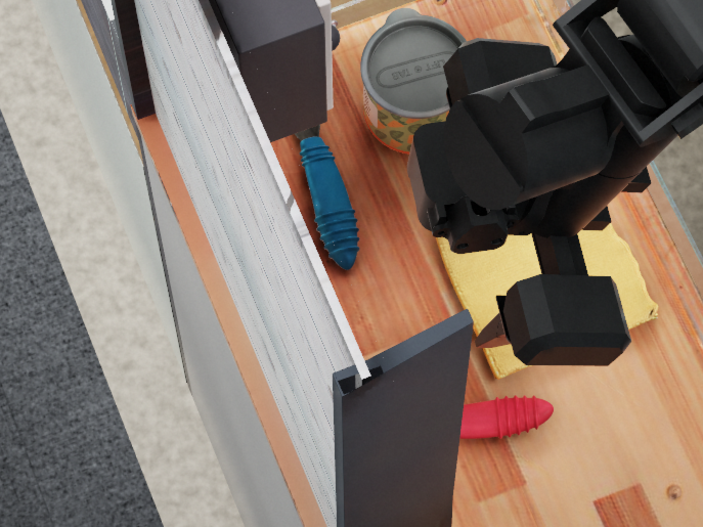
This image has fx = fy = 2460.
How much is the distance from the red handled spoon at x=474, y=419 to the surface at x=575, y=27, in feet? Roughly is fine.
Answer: 1 foot
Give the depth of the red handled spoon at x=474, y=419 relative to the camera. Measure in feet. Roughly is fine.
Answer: 5 feet
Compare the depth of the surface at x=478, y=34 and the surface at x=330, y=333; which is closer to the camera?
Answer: the surface at x=330, y=333
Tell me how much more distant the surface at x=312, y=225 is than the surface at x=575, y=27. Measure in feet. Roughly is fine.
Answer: 1 foot
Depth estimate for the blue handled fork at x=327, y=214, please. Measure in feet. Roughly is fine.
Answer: 5 feet
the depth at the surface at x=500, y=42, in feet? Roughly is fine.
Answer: 4 feet
